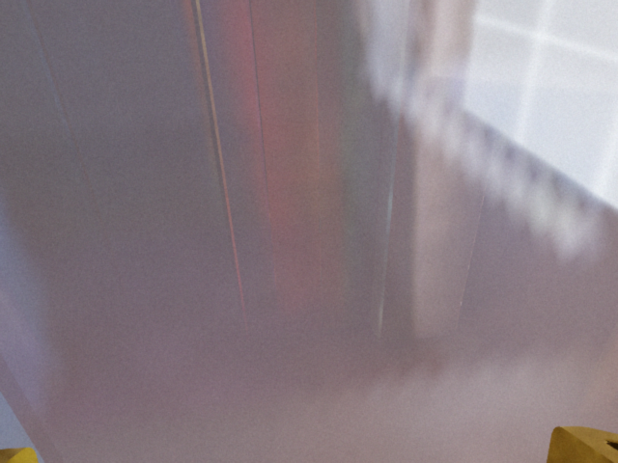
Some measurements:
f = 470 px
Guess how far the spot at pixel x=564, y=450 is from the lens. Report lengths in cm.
roughly 8.7cm
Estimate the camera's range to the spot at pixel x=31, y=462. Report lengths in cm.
roughly 8.7cm
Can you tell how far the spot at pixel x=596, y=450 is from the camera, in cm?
roughly 7.8cm
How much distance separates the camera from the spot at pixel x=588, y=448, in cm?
roughly 8.0cm
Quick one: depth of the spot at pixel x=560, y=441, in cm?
roughly 8.9cm
